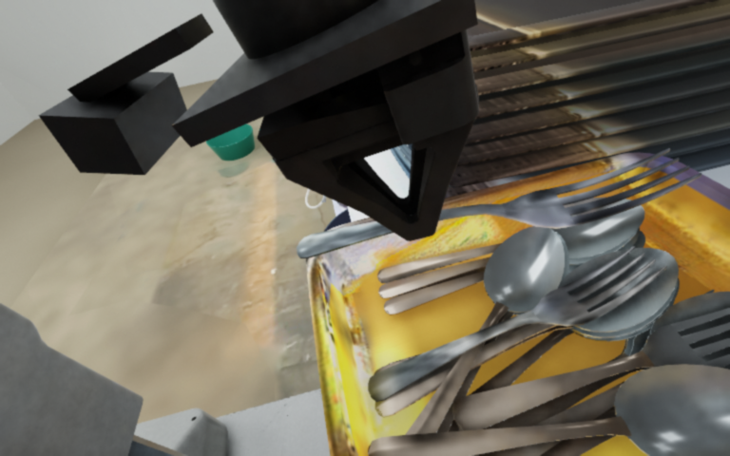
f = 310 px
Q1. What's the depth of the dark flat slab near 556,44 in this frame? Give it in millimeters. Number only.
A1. 211

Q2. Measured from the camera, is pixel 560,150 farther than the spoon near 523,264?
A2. yes

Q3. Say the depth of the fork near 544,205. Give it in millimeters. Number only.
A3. 152

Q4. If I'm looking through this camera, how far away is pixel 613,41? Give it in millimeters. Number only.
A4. 204

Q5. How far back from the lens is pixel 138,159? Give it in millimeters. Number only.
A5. 113

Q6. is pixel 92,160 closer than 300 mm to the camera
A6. yes

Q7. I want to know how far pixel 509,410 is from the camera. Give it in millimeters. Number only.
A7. 163

